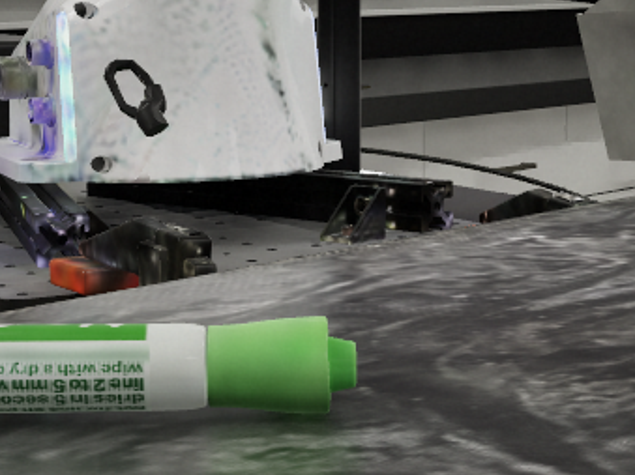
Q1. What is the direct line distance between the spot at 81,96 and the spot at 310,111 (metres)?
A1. Roughly 0.123 m

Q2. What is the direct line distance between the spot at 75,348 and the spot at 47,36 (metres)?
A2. Roughly 0.660 m

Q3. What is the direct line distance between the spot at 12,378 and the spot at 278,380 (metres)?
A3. Roughly 0.049 m

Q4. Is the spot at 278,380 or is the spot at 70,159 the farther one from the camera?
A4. The spot at 70,159

